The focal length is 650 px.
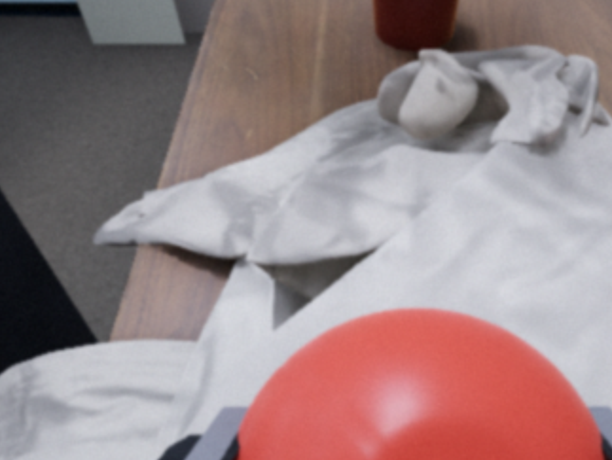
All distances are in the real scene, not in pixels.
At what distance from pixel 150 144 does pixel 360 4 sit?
135.5 centimetres

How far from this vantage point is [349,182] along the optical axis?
41.1 centimetres

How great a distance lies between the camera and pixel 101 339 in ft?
4.933

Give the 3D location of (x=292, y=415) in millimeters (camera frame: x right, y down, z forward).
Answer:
(-2, 25, 87)

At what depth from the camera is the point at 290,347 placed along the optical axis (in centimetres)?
30.5

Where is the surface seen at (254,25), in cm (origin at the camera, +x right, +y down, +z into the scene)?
(-4.7, -19.7, 66.9)

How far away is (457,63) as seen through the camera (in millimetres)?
425

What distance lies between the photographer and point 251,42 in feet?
2.130

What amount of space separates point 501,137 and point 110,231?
0.978ft

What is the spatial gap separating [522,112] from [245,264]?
203 millimetres

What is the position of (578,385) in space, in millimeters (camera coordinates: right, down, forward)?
(120, 68, 272)

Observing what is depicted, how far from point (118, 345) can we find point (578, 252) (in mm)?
273

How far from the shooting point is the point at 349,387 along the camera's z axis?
0.279ft

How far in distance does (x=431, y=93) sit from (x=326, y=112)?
0.158 m

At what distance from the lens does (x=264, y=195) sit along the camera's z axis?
1.505ft

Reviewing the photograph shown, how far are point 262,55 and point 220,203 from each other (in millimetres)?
217

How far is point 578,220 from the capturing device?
0.341 m

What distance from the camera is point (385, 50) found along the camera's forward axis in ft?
2.053
